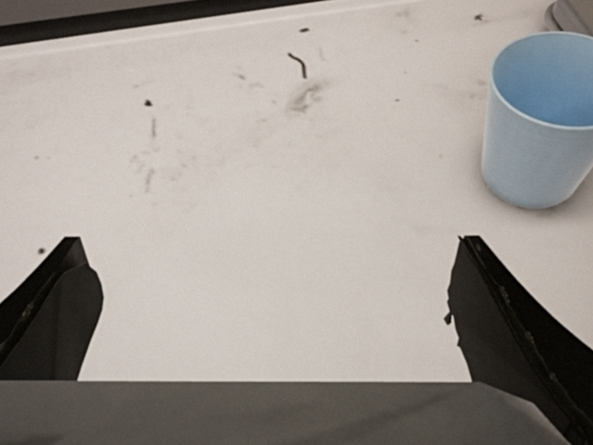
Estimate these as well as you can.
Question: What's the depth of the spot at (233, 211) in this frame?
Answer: 360 mm.

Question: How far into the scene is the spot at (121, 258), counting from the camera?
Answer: 349 mm.

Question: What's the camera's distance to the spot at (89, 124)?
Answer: 422 mm.

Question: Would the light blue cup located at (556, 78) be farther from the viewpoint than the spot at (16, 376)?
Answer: Yes.

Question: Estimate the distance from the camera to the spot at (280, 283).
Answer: 327 mm.

